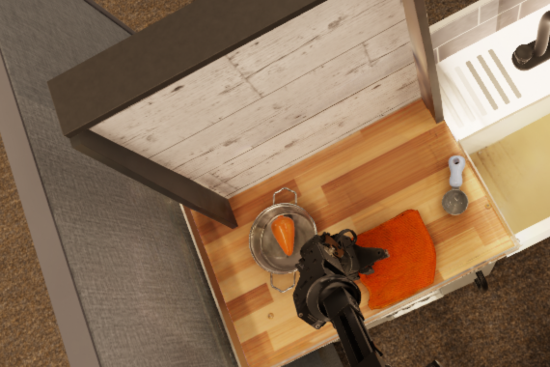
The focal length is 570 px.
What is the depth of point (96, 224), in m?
0.680
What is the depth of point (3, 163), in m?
1.584
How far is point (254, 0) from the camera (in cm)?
50.2
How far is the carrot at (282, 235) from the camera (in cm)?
78.2
